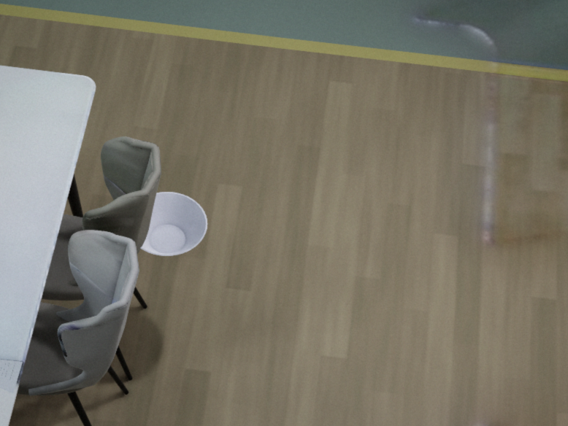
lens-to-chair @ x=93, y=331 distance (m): 4.01
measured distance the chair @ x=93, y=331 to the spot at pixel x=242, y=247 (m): 1.28
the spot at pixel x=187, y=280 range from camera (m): 5.11
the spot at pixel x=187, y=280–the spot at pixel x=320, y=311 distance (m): 0.47
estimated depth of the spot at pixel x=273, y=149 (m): 5.50
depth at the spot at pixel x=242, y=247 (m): 5.21
